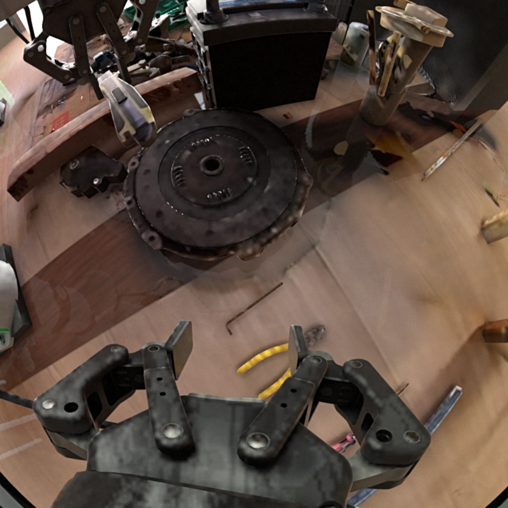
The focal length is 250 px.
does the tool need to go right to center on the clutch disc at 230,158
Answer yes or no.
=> no
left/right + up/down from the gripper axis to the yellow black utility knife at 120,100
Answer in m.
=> 0.119 m to the left / 0.190 m up
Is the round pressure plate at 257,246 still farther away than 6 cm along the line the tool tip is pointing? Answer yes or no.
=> yes
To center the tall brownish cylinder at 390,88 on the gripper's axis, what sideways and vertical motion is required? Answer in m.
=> 0.223 m to the right / 0.291 m up
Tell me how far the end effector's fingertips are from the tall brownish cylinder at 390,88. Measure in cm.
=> 42.0 cm
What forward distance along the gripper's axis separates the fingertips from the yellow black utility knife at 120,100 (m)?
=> 0.055 m
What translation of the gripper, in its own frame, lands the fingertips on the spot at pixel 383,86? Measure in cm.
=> 18.8 cm to the right / 26.8 cm up / 16.6 cm forward
